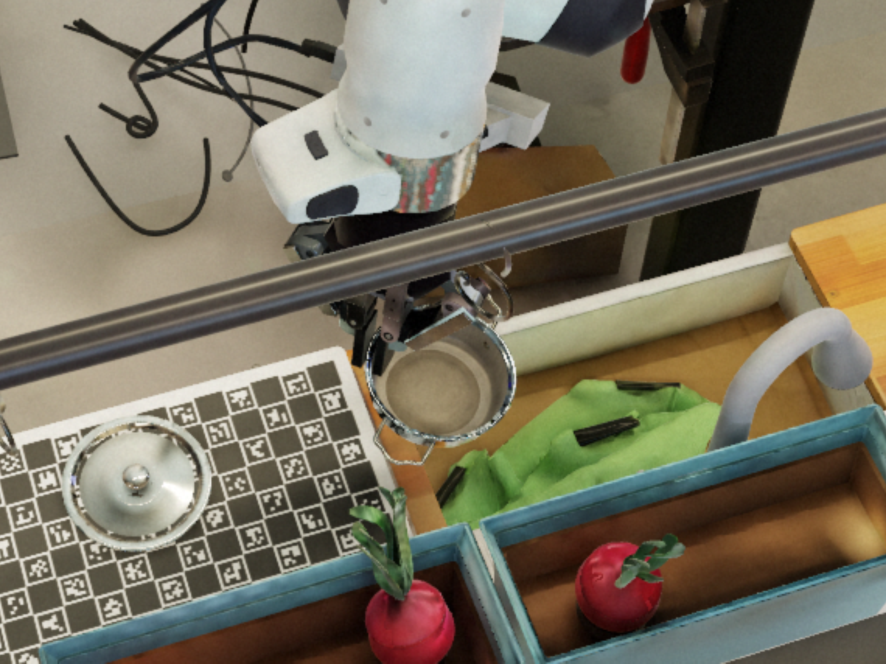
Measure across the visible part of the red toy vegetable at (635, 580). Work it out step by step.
Real size ~ 4.7 cm
Edge pixels: (587, 558), (662, 593)
Size in the image = sqrt((662 - 587)**2 + (593 - 558)**2) = 83 px
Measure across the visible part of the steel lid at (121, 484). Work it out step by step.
Real size ~ 7.6 cm
Edge pixels: (79, 484), (193, 484)
Size in the image = 193 - 79 = 114 px
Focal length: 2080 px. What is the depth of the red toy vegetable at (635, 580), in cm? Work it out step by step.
Depth = focal length * real size / size in the image = 2080 * 4.7 / 83 = 117.8 cm
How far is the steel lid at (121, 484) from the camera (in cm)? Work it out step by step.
Depth = focal length * real size / size in the image = 2080 * 7.6 / 114 = 138.7 cm
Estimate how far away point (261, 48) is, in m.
2.40
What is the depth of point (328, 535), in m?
1.36
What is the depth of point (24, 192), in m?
2.29
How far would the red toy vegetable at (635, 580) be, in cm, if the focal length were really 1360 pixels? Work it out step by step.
Depth = focal length * real size / size in the image = 1360 * 4.7 / 83 = 77.0 cm
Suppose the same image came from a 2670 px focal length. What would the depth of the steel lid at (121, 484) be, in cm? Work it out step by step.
Depth = focal length * real size / size in the image = 2670 * 7.6 / 114 = 178.0 cm
